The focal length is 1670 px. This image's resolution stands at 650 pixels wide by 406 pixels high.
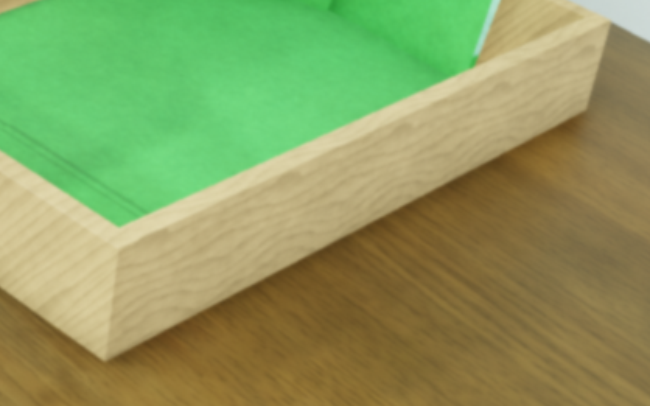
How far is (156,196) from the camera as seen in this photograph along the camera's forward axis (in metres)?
0.579

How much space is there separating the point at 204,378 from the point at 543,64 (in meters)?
0.220

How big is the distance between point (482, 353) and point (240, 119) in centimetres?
14.2

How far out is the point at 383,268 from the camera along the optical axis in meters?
0.589

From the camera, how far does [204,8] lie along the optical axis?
711 mm

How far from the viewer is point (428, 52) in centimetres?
70.2

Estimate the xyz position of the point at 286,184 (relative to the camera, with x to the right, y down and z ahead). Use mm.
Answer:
(-13, -6, 553)

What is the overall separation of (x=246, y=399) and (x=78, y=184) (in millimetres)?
111

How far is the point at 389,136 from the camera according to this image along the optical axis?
1.945ft

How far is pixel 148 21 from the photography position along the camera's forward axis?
693mm

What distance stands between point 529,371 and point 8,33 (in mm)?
256

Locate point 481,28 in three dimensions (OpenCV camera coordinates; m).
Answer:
(0.064, -0.071, 0.687)

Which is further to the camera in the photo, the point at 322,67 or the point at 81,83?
the point at 322,67

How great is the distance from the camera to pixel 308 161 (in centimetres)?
55.7

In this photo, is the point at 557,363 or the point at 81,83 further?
the point at 81,83

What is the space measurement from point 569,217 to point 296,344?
14.8 centimetres

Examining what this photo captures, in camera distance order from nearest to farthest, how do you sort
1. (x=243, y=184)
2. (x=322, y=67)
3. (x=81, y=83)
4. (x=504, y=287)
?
1. (x=243, y=184)
2. (x=504, y=287)
3. (x=81, y=83)
4. (x=322, y=67)

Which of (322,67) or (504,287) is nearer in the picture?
(504,287)

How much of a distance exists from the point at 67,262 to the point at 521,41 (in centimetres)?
27.6

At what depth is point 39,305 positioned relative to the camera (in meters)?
0.529

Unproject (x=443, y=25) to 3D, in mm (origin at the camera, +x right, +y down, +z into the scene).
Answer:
(49, -74, 696)

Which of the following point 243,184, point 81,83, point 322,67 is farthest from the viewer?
point 322,67

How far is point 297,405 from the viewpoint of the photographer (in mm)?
516
